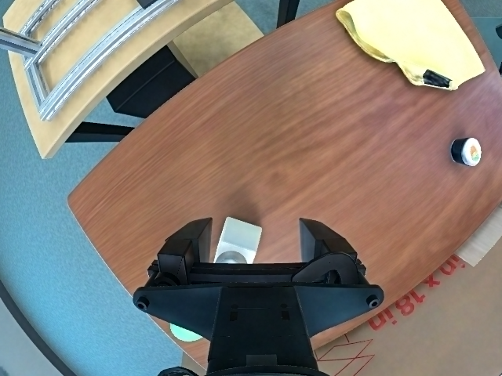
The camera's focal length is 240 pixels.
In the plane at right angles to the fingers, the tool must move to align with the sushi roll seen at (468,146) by 230 mm right and 62 mm up.
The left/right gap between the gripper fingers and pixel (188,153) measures 63 mm left.
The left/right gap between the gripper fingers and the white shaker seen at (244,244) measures 8 mm left.
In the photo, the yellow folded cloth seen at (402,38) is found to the right of the gripper.
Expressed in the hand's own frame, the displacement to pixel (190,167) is 62 mm left, 27 mm up and 97 mm forward.
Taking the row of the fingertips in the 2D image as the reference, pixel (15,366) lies below it.
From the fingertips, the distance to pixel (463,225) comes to 287 mm.
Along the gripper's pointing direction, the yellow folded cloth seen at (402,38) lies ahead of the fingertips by 80 mm.
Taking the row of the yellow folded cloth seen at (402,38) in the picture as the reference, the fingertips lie below it.
